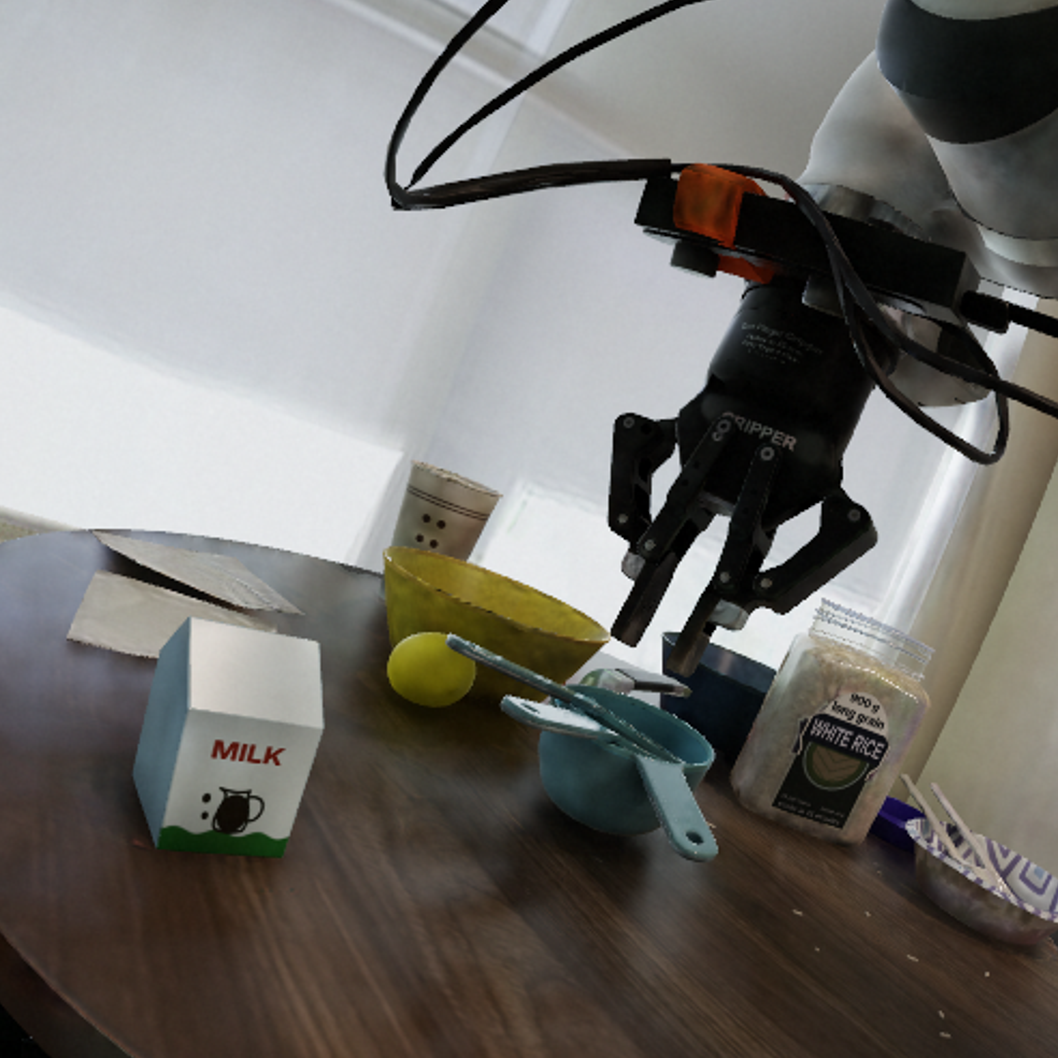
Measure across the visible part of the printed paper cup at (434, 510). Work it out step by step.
Real size ≈ 7.5 cm
Endpoints: (402, 502), (485, 524)
Apparent size = √((485 - 402)² + (524 - 502)²) = 86 px
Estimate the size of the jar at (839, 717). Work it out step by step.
Real size ≈ 15.1 cm
Endpoints: (790, 827), (883, 623)
Apparent size = √((883 - 790)² + (827 - 623)²) = 224 px
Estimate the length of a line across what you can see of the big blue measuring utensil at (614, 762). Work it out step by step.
Real size ≈ 8.4 cm
Endpoints: (539, 738), (696, 789)
Apparent size = √((696 - 539)² + (789 - 738)²) = 165 px
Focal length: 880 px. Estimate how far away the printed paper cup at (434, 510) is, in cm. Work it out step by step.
Distance = focal length · real size / apparent size = 880 · 7.5 / 86 = 76.7 cm
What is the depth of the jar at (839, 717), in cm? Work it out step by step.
Distance = focal length · real size / apparent size = 880 · 15.1 / 224 = 59.3 cm
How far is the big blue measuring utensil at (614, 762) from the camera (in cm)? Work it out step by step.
Distance = focal length · real size / apparent size = 880 · 8.4 / 165 = 44.8 cm
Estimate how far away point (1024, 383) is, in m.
1.875
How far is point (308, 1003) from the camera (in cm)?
23.3
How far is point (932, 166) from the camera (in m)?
0.347
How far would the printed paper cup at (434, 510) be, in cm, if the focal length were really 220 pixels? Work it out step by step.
Distance = focal length · real size / apparent size = 220 · 7.5 / 86 = 19.2 cm
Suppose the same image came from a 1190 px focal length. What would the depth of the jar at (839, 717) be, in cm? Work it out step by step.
Distance = focal length · real size / apparent size = 1190 · 15.1 / 224 = 80.2 cm
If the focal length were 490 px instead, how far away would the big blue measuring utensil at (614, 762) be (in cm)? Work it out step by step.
Distance = focal length · real size / apparent size = 490 · 8.4 / 165 = 24.9 cm
